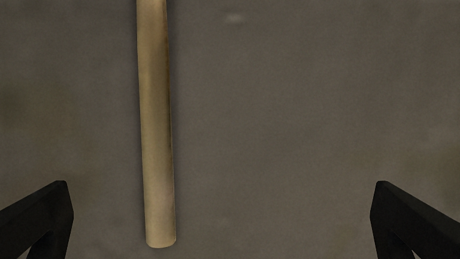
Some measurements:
The off-center distance of the hammer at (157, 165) from the gripper centerline is 0.059 m left.
The off-center distance of the spot at (164, 213) from the gripper centerline is 0.055 m left.
The off-center distance of the spot at (175, 233) from the gripper centerline is 0.047 m left.
The off-center distance of the spot at (160, 120) from the gripper centerline is 0.055 m left.
Measured along the approach axis, the fingertips are short of the hammer by 0.204 m.
In this image, the depth of the spot at (164, 213) is roughly 0.395 m.
